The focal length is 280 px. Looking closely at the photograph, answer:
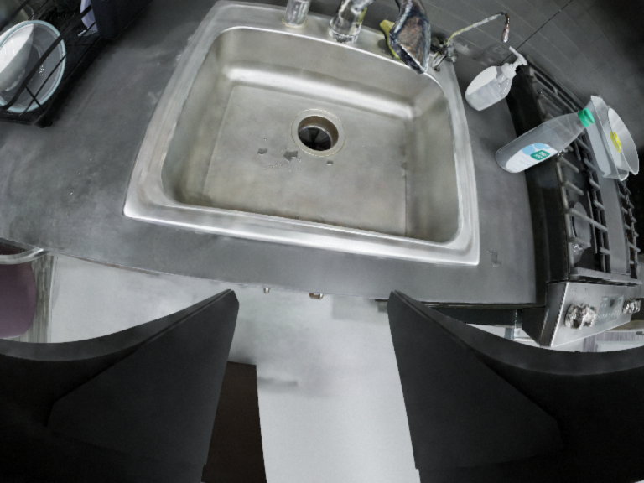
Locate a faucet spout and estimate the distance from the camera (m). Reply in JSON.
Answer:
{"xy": [403, 36], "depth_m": 0.218}

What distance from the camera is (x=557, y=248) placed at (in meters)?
0.413

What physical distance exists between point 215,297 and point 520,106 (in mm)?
758

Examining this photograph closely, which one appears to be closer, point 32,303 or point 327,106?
point 327,106

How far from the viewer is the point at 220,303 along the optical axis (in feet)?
0.307

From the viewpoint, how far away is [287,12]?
15.46 inches

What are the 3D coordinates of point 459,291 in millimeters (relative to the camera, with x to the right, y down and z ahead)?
(220, 79, 402)

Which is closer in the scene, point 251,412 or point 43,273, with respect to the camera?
point 251,412

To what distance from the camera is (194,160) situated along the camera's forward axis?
45.1 centimetres

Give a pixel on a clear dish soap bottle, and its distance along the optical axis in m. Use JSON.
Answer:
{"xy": [525, 147], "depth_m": 0.401}

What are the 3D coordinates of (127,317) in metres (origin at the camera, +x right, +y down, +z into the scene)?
(-0.855, 0.334, 0.989)

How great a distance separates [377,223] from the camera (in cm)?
53.1

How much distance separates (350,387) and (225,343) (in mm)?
1264

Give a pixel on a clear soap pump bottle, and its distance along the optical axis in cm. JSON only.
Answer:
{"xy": [495, 86], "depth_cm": 41.0}

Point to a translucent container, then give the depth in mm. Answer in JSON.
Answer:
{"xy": [619, 136], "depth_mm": 472}

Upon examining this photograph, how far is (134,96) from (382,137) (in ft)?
1.631

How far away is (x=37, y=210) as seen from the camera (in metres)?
0.262

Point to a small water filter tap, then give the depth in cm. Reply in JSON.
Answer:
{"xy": [438, 58], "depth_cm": 46.2}

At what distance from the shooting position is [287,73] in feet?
1.714

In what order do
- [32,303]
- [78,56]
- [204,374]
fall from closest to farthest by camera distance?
[204,374] → [78,56] → [32,303]

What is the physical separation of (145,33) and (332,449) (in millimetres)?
1638

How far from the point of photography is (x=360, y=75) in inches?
20.37
